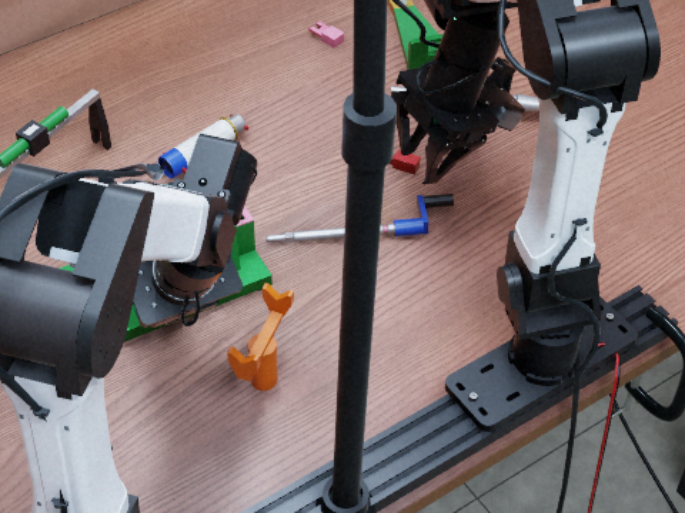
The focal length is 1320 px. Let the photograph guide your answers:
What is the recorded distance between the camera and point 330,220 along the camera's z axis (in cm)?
148.3

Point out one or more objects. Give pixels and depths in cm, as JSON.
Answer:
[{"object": "crank", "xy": [418, 224], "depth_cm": 145.5}, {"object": "fork bracket", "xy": [256, 372], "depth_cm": 130.2}, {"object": "pink pronged block", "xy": [327, 36], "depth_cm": 167.9}, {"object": "bar", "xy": [53, 124], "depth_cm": 144.7}]

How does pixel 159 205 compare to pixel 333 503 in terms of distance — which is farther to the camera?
pixel 333 503

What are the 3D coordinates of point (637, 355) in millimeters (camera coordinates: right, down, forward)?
(301, 101, 1343)

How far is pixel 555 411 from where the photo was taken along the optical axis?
1.312 meters

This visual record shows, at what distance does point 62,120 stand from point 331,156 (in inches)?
12.26

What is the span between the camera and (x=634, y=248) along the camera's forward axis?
1.461m

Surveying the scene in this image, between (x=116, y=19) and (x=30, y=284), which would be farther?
(x=116, y=19)

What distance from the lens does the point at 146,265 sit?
1.231m

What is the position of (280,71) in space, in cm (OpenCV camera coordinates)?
(-7.7, -23.1, 165.2)

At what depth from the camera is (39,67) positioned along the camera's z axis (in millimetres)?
1649

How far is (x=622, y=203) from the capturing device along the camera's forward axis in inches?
59.40

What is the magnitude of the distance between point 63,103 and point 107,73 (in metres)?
0.073

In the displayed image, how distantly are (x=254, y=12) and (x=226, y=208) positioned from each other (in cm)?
68.9

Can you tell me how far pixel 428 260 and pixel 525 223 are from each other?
272 millimetres

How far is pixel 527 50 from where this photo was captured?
1051 millimetres

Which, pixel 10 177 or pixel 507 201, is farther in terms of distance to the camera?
pixel 507 201

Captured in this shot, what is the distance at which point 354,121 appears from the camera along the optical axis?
0.816m
